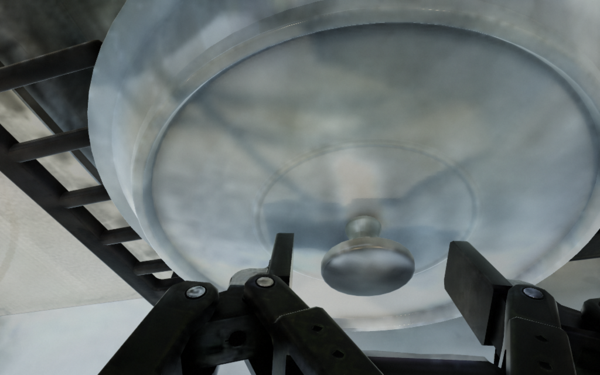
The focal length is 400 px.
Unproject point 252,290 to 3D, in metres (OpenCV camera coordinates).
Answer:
(-0.013, 0.028, 0.111)

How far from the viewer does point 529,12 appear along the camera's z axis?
0.367ft

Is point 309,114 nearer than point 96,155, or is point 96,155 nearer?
point 309,114

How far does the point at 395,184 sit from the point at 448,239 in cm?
4.7

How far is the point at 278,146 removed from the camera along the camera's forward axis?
5.83 inches

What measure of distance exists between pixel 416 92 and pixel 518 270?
126mm

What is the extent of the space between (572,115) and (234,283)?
0.12 m

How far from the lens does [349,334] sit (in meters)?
0.31

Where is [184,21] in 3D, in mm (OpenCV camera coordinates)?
(-36, -51, 125)

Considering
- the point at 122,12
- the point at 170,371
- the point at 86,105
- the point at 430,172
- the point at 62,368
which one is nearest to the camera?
the point at 170,371

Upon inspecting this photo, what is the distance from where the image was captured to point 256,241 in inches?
7.51

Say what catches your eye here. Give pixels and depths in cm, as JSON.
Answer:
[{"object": "hob grate", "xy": [95, 237], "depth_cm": 23.9}]

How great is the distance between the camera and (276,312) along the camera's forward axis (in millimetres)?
102

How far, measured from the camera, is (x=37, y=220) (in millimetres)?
305

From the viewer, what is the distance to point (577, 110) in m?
0.13

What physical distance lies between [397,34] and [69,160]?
8.97 inches

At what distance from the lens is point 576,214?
0.563 feet

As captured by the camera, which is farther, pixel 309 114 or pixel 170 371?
pixel 309 114
